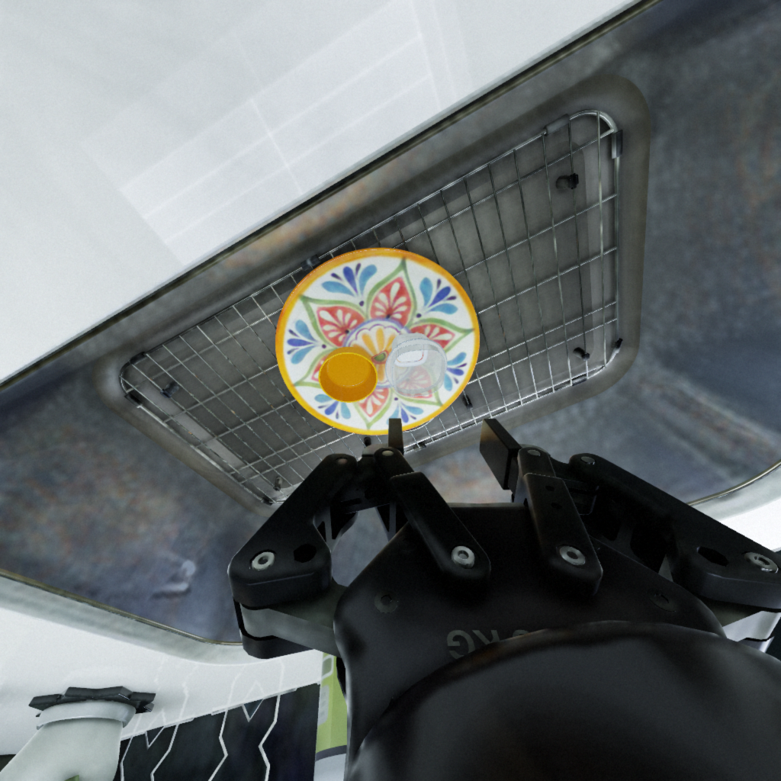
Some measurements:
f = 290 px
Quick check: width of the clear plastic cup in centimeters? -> It's about 7cm across.
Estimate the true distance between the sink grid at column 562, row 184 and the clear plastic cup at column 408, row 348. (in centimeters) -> Straight line: 25cm.
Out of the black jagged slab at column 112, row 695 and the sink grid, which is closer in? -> The sink grid is closer.
